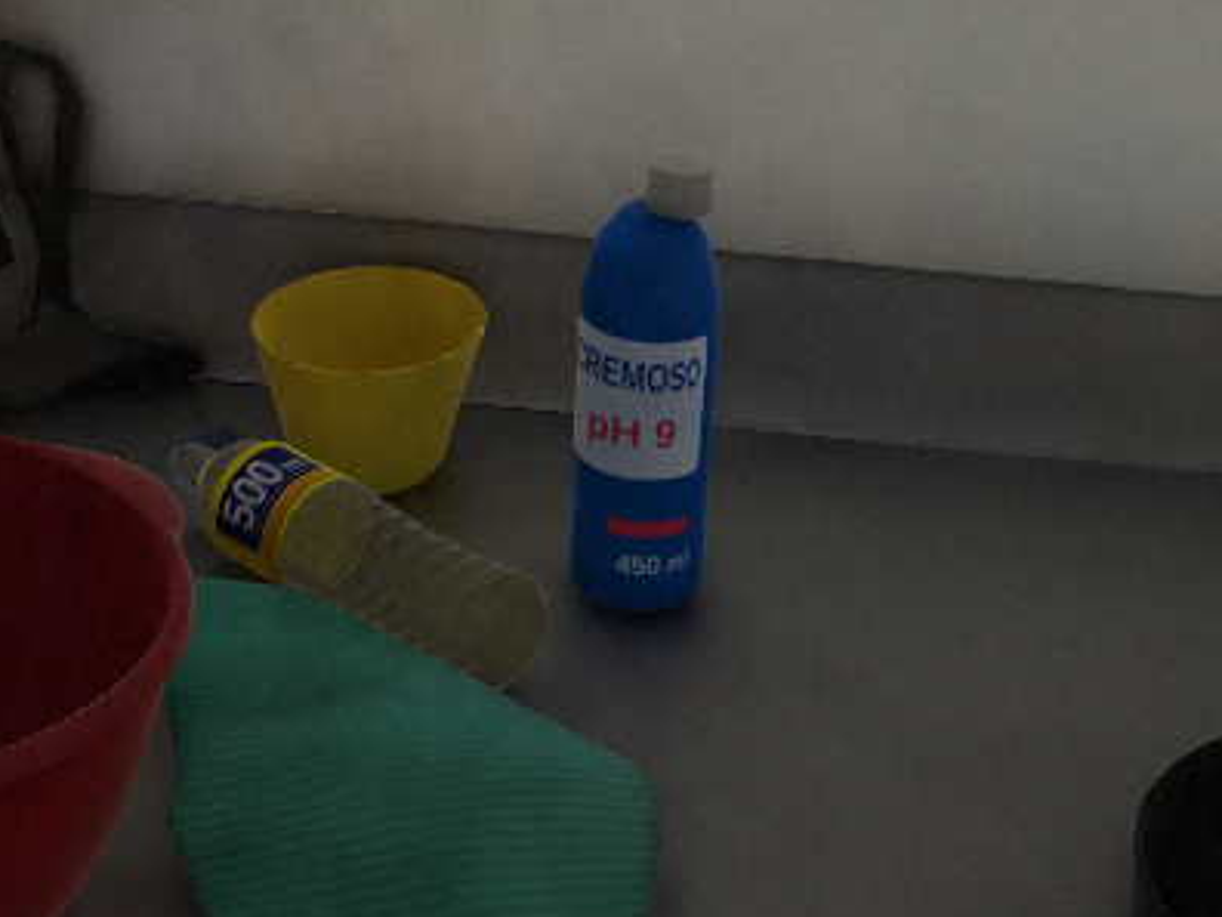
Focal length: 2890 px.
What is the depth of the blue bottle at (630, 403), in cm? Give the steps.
Actual span ≈ 6.1 cm
Edges: (577, 400), (712, 409)
Span in pixels = √((712 − 577)² + (409 − 400)²) = 135 px
Depth = focal length × actual span ÷ span in pixels = 2890 × 6.1 ÷ 135 = 130.6 cm
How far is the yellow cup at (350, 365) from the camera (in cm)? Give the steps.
Actual span ≈ 10.3 cm
Edges: (253, 334), (459, 400)
Span in pixels = √((459 − 253)² + (400 − 334)²) = 216 px
Depth = focal length × actual span ÷ span in pixels = 2890 × 10.3 ÷ 216 = 137.8 cm
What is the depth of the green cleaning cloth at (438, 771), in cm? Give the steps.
Actual span ≈ 18.4 cm
Edges: (176, 777), (638, 767)
Span in pixels = √((638 − 176)² + (777 − 767)²) = 462 px
Depth = focal length × actual span ÷ span in pixels = 2890 × 18.4 ÷ 462 = 115.1 cm
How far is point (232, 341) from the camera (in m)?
1.483
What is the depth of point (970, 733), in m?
1.283
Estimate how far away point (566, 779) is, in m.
1.151
